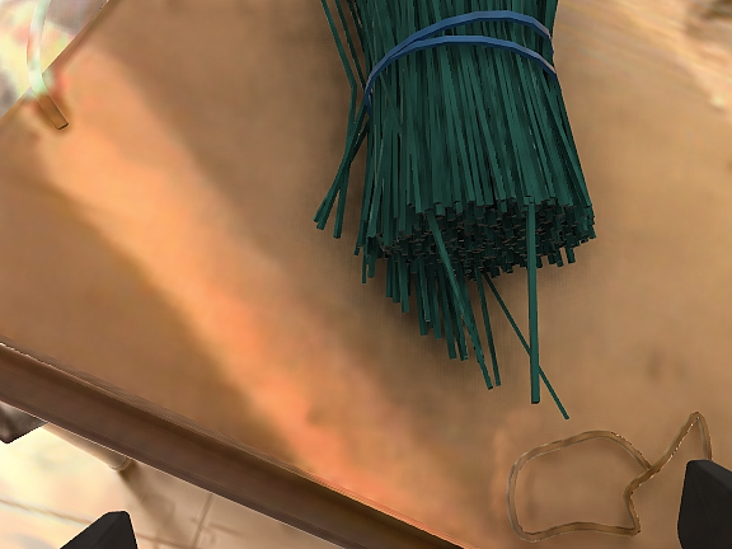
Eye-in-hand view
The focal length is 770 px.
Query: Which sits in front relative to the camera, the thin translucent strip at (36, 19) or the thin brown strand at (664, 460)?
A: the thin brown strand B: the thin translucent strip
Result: A: the thin brown strand
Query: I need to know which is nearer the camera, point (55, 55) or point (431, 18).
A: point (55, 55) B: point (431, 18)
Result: B: point (431, 18)
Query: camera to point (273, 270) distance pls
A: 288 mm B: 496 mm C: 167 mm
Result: C: 167 mm
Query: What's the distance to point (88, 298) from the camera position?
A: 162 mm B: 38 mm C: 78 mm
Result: A: 162 mm
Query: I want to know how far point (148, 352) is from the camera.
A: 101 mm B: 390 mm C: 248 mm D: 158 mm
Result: D: 158 mm
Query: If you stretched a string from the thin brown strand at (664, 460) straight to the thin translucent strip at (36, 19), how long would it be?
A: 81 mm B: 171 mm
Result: B: 171 mm
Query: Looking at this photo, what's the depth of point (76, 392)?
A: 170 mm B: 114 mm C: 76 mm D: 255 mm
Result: A: 170 mm
